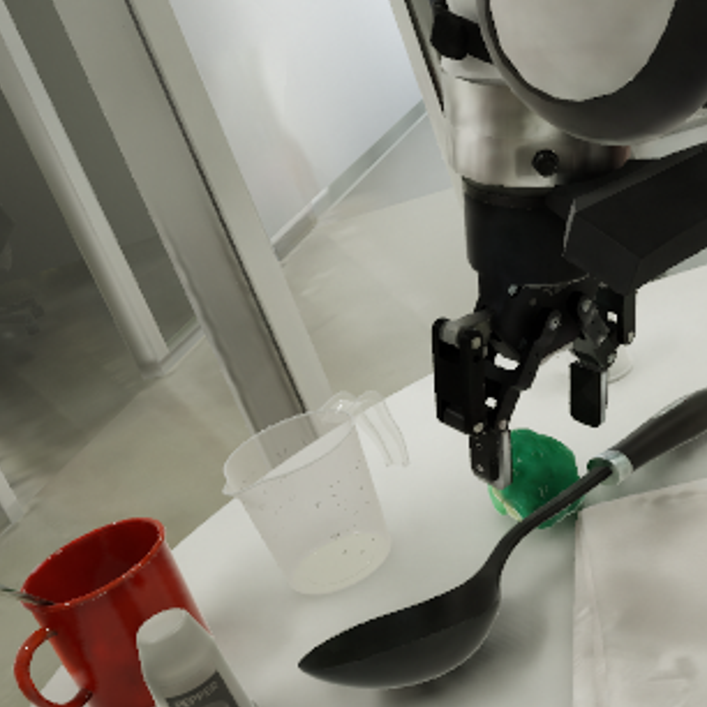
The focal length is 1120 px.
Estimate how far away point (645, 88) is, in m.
0.365
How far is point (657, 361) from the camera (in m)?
0.785
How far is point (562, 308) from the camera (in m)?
0.581
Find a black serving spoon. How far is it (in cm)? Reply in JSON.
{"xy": [437, 648], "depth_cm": 51.1}
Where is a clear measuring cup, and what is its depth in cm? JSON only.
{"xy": [308, 527], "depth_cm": 63.1}
